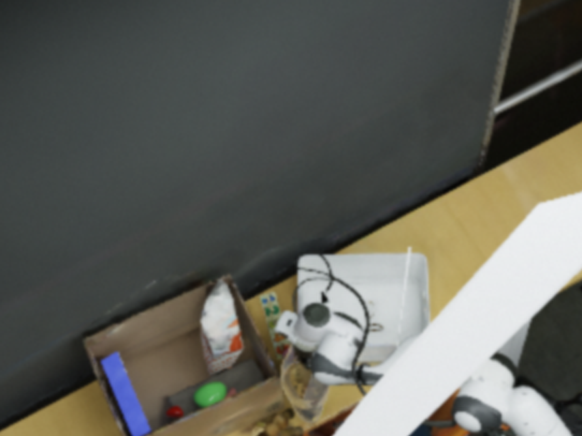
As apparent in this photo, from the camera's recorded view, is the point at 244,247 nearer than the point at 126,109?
No

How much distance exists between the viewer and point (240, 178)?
3452mm

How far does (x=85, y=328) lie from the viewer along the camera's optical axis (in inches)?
145.34

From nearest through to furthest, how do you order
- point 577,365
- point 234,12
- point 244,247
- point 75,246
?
point 234,12
point 75,246
point 244,247
point 577,365

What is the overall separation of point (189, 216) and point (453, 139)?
0.94 metres

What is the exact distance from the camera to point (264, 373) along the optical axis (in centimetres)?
385.1

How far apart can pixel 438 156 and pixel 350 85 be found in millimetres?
737

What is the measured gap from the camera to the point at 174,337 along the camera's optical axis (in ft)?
12.83

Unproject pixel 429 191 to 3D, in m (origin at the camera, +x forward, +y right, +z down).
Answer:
(4.199, 0.444, -0.085)

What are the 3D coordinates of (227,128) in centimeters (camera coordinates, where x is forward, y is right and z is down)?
(320.2, -15.7, -22.2)

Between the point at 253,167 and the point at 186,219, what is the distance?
0.763 feet

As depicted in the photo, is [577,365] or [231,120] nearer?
[231,120]

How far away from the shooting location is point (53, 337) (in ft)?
11.92

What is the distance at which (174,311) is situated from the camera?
374.5 centimetres

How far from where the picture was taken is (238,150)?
332.4 centimetres

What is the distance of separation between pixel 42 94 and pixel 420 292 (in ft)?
5.34

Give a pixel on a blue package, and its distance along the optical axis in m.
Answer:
(137,427), 3.541 m

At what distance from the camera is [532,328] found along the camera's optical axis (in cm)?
471.1
